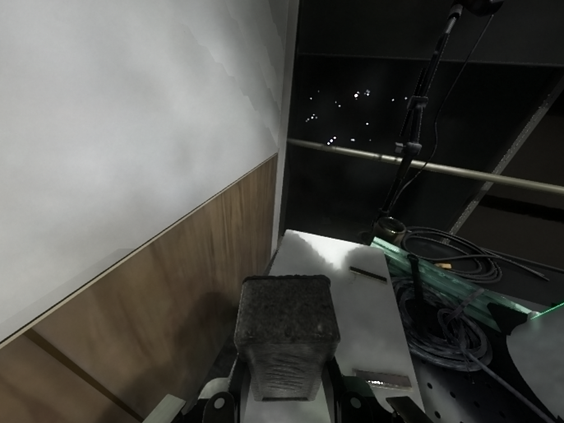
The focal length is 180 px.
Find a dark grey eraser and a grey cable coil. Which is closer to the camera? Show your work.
Dark grey eraser: pixel (293, 338), depth ≈ 8.3 cm
Grey cable coil: pixel (447, 346), depth ≈ 25.5 cm
Depths: 8.3 < 25.5
Closer to the camera: dark grey eraser
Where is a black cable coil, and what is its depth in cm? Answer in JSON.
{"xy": [462, 274], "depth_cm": 38.5}
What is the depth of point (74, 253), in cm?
28.5
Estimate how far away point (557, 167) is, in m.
0.841
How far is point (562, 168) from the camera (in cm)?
83.6
